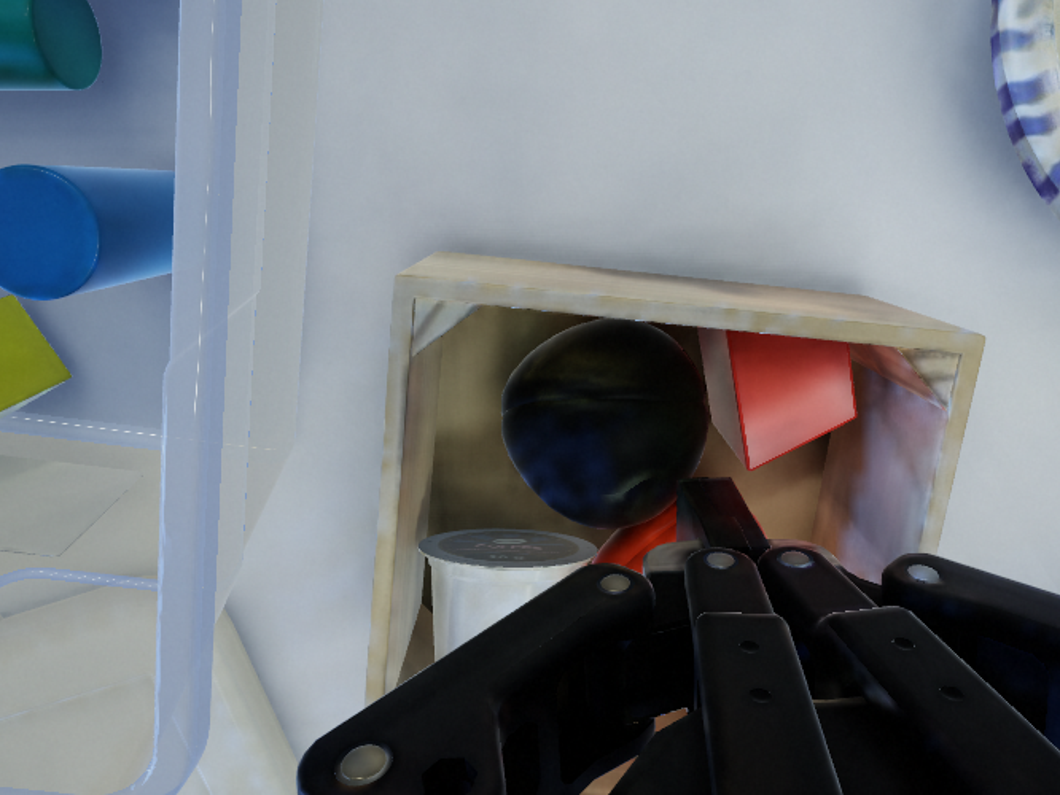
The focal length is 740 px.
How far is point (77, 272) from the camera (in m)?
0.158
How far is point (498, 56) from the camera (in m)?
0.210
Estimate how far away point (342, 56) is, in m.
0.210
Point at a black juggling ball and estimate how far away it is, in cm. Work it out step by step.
Position in the image: (575, 441)
Endpoints: (552, 337), (666, 508)
Size in pixels = sqrt((666 - 552)^2 + (508 - 337)^2) = 206 px
Physical size ≈ 5.2 cm
Depth = focal length * physical size / size in pixels = 740 * 5.2 / 206 = 18.7 cm
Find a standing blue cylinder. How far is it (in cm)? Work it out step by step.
Position in the image: (31, 258)
Endpoints: (67, 297), (71, 167)
Size in pixels = sqrt((71 - 67)^2 + (297 - 167)^2) = 130 px
Physical size ≈ 2.8 cm
Depth = focal length * physical size / size in pixels = 740 * 2.8 / 130 = 15.9 cm
